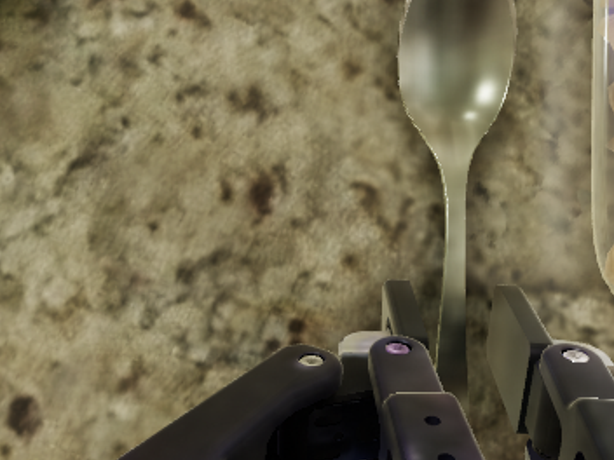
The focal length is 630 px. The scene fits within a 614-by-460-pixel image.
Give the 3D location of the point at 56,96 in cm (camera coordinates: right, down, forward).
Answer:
(-7.1, -3.8, 18.3)

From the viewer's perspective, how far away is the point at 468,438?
9.0cm

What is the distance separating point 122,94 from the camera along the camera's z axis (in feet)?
0.603

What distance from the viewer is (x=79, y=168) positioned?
18.1cm

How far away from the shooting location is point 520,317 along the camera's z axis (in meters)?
0.144

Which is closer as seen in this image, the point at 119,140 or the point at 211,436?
the point at 211,436

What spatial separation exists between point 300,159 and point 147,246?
5.0cm

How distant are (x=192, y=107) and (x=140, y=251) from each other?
0.144ft

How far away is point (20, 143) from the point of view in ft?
0.596

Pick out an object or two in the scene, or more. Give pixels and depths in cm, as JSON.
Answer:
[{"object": "spoon", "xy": [466, 35], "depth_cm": 18.1}]

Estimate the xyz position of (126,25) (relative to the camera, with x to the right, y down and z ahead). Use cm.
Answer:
(-5.2, -5.9, 18.7)

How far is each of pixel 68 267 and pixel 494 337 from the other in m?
0.117

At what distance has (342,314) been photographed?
6.97 inches

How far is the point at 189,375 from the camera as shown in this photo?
17.4cm

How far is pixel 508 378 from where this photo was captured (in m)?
0.146

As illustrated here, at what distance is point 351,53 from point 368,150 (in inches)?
1.17

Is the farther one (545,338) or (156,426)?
(156,426)

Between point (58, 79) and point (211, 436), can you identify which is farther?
point (58, 79)
